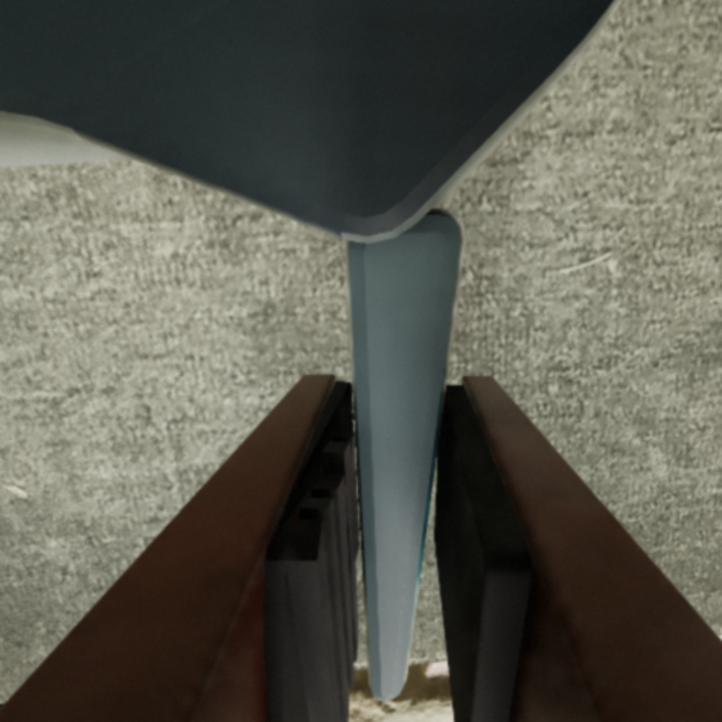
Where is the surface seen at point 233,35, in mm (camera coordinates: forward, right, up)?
(40, -9, 23)

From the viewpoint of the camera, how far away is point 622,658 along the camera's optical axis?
0.058 feet

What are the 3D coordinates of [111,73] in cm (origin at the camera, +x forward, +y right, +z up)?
(4.2, -1.8, 2.1)

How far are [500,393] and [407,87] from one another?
1.24 inches

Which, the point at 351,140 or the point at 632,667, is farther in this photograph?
the point at 351,140

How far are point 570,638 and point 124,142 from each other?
4.8 cm

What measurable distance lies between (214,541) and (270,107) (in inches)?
1.30

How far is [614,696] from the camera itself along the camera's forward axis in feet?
0.05

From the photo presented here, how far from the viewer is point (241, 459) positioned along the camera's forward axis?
1.54 inches

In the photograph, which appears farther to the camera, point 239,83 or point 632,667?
point 239,83

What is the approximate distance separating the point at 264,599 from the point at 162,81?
0.129 feet

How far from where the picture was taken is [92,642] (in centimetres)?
2.1

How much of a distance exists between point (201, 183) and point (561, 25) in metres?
0.03

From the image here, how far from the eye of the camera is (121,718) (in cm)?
1.8

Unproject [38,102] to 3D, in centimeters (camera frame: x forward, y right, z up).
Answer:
(4.3, -2.4, 1.9)

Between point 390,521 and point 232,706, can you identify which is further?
point 390,521

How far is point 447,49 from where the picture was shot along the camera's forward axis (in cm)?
3.8

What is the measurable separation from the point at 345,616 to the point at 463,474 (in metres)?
0.02

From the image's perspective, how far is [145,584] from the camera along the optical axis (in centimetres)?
2.5

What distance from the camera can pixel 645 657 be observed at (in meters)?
0.02

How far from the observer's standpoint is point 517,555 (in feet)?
0.09
